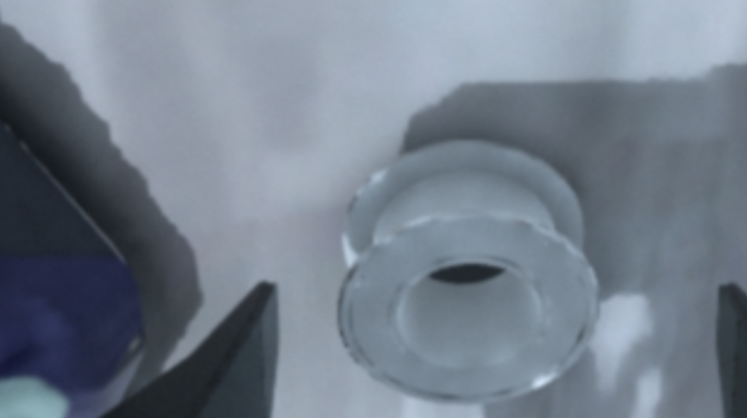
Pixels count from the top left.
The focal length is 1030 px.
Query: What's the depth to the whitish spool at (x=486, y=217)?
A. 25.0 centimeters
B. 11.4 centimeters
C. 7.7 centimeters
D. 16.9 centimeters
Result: D
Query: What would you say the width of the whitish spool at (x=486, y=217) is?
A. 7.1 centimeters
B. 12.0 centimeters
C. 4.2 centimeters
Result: C
